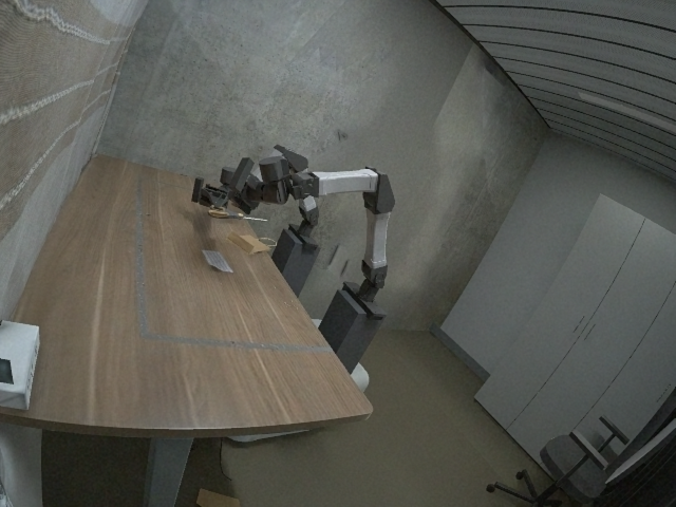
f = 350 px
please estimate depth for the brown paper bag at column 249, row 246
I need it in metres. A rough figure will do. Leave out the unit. 1.2
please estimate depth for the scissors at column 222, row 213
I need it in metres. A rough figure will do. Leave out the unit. 1.1
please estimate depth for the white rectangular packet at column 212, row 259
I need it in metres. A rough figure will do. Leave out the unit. 1.0
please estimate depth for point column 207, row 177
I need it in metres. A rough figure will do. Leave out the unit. 1.7
